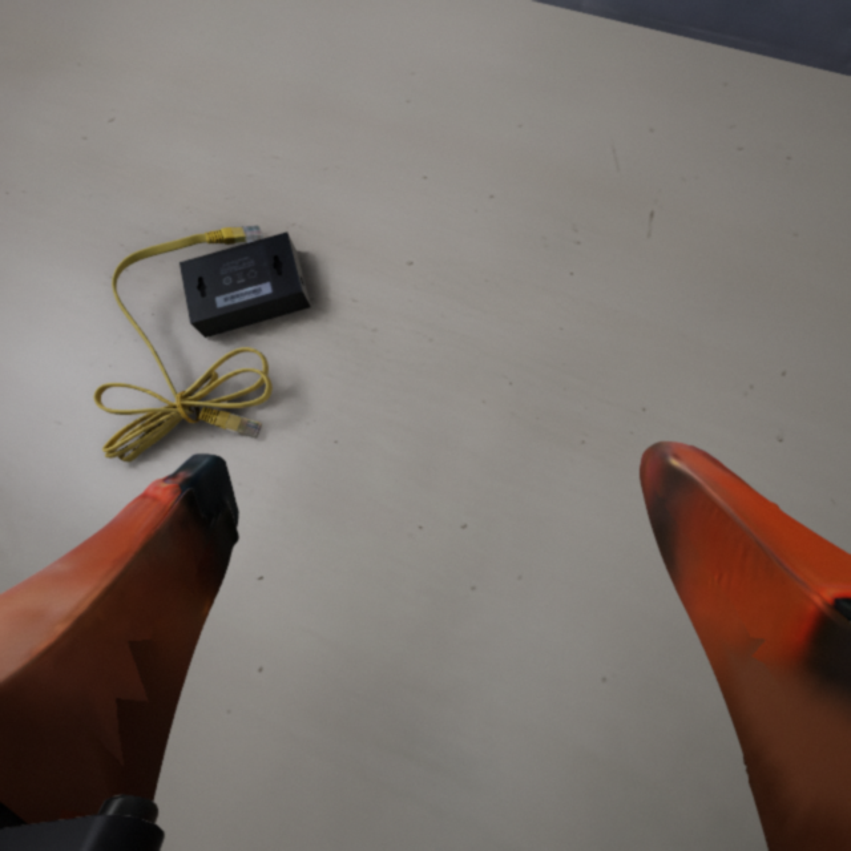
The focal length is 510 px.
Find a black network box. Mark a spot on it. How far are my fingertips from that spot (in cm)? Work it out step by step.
Where the fingertips would meet: pixel (445, 479), depth: about 11.8 cm
Black network box: pixel (269, 271), depth: about 36.7 cm
Ahead = object depth - fingertip depth = 36.7 - 11.8 = 24.9 cm
Right of the fingertips: about -11.7 cm
Down from the fingertips: about -12.3 cm
Straight-line distance = sqrt(ahead^2 + right^2 + down^2) = sqrt(24.9^2 + (-11.7)^2 + (-12.3)^2) = 30.1 cm
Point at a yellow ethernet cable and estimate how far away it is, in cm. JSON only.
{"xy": [182, 404], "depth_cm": 34.4}
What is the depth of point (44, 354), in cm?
38.3
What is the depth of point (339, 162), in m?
0.419
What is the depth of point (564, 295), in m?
0.375
